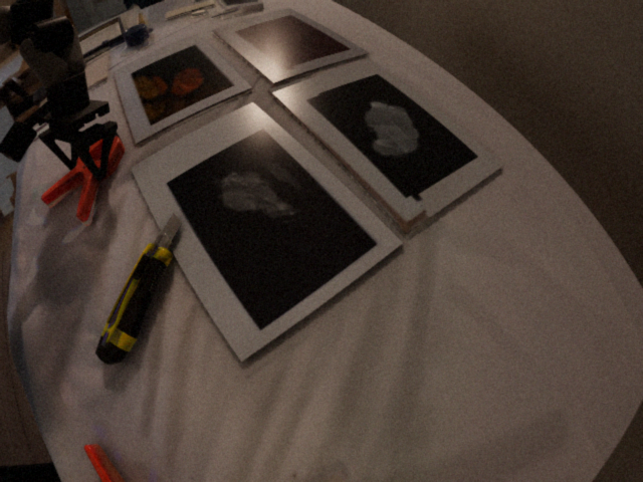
The segment joining the point at [372, 145] and the orange spring clamp @ [52, 197] has a length of 0.46 m.
As the crow flies, the point at [330, 306] to the point at [377, 171] is 0.18 m.
The z-distance from the camera to the orange spring clamp @ [52, 197] is 0.34 m.
Comparing how far the point at [519, 47] and the point at [642, 229] are from the camera, the farther is the point at [519, 47].
